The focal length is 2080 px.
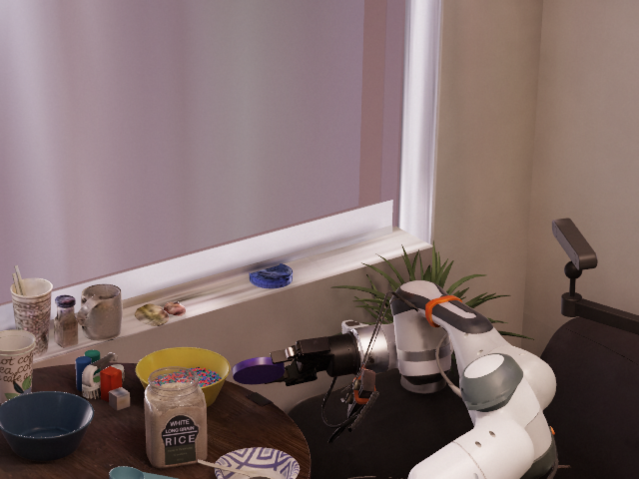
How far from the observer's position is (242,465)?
3.64 metres

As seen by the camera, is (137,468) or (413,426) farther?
(413,426)

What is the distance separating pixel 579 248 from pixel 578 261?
0.03 m

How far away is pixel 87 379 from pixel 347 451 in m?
1.03

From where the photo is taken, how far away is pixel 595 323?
16.152ft

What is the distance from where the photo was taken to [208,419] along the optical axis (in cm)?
381.9

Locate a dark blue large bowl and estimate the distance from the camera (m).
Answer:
(31, 420), 3.764 m

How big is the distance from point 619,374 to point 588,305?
1239 mm

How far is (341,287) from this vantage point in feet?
15.85

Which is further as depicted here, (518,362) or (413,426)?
(413,426)

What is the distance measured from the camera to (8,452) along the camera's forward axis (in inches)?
145.66

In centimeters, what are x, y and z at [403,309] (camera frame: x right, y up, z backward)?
(14.8, -12.4, -366.2)

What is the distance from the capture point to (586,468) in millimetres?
4783

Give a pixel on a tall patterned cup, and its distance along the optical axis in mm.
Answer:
[38, 316], 4401 mm

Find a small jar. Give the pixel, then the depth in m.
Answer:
(64, 324), 4.469 m

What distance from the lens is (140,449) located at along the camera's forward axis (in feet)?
12.19

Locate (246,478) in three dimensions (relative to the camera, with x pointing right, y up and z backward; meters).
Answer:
(-0.127, -0.415, -3.622)

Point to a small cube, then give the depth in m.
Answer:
(117, 398), 3.836 m

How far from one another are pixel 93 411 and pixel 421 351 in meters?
0.59

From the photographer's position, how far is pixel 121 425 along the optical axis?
3.79 meters
